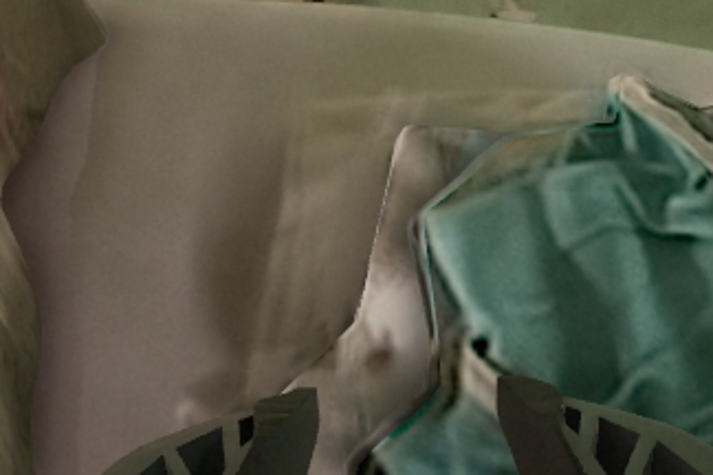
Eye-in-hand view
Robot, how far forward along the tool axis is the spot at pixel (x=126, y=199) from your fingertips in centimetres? 9.2cm
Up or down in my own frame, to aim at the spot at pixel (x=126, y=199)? up
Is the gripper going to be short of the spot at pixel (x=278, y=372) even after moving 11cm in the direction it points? nope
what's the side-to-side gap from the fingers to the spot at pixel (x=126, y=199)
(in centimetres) left: 9.8cm
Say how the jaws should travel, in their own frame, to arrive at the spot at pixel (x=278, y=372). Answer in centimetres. left: 3.7cm / down: 1.4cm / forward: 5.1cm
